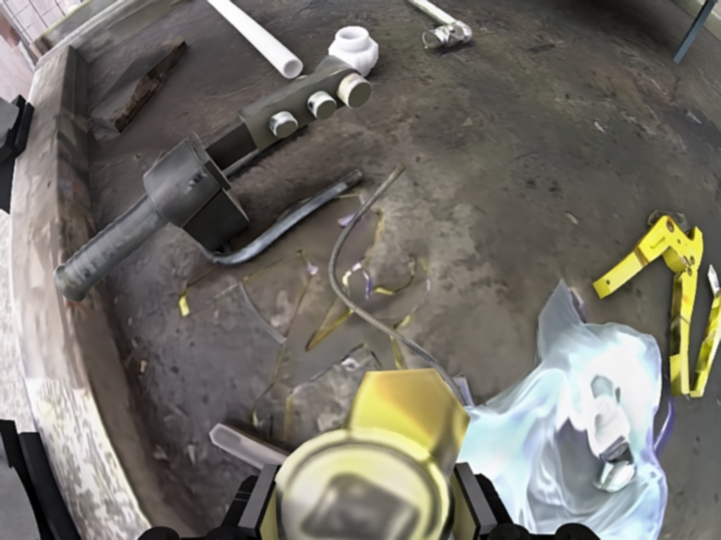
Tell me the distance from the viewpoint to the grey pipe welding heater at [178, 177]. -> 9.3 inches
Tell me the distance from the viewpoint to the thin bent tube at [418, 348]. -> 10.5 inches
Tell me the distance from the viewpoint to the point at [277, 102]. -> 10.3 inches
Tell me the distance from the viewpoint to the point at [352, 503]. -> 3.7 inches
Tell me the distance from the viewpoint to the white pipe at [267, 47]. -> 16.9 inches
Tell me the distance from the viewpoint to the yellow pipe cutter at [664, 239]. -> 11.7 inches
